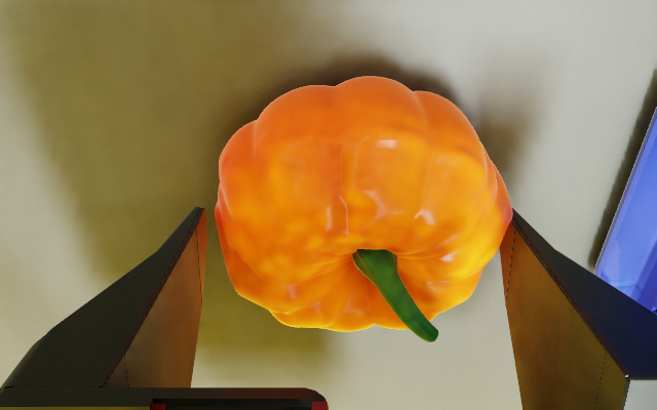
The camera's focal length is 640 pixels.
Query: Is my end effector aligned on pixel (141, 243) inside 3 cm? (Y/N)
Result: N
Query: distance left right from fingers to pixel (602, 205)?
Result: From here, 8.2 cm right.
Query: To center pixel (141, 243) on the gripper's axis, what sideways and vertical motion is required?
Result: You'd move 7.3 cm left and 1.3 cm down.
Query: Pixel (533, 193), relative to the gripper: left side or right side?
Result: Right, no doubt.
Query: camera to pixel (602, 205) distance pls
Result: 20.9 cm from the camera.
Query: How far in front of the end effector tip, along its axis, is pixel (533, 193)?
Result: I'd say 1.8 cm.
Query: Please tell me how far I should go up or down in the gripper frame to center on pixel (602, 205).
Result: Go 0.5 cm up.
